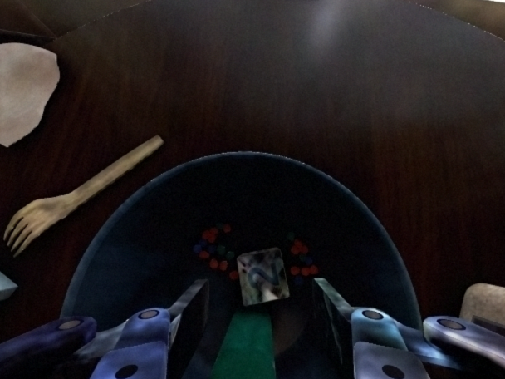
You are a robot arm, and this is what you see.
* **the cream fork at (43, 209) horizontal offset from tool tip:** 17.6 cm to the left
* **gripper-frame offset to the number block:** 0.4 cm to the left / 0.5 cm up / 2.8 cm forward
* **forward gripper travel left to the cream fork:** 5.5 cm
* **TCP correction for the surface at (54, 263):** 16.9 cm to the left / 0.2 cm up
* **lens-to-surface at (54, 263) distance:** 17.0 cm
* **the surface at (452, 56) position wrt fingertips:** 20.1 cm to the right / 20.6 cm up / 8.5 cm forward
